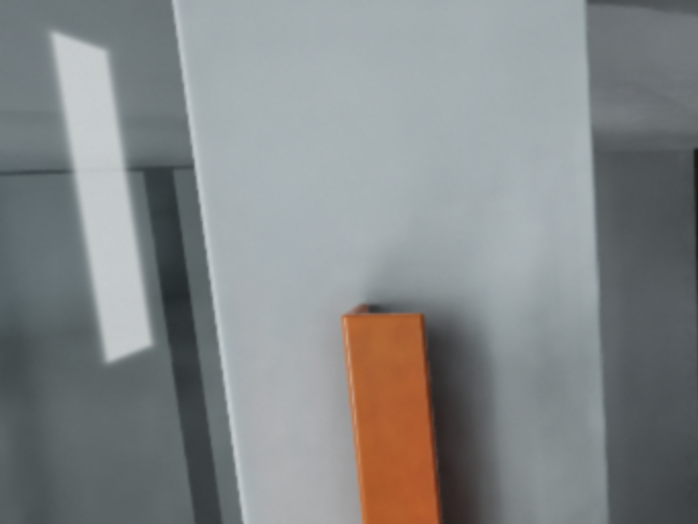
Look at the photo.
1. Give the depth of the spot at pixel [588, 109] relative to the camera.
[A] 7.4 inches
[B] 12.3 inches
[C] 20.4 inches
[A] 7.4 inches
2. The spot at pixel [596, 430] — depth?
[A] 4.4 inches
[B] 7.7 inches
[B] 7.7 inches
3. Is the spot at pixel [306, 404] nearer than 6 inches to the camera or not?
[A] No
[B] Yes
[A] No
